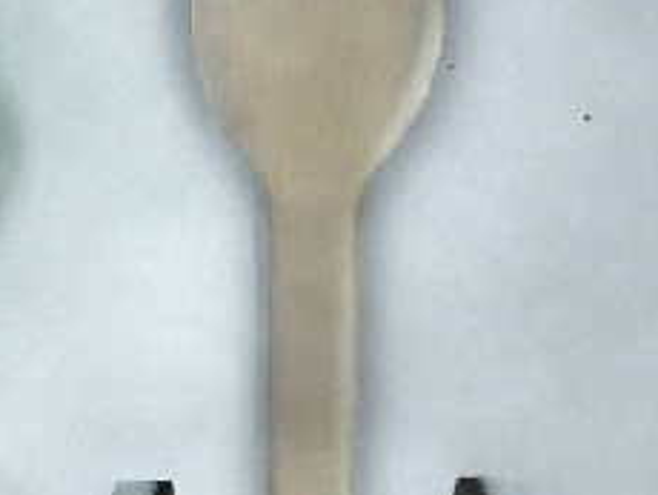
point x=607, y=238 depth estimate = 6 inches
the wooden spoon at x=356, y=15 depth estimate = 6 inches
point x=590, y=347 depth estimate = 7 inches
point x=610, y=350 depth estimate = 7 inches
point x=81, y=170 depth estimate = 6 inches
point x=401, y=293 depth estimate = 6 inches
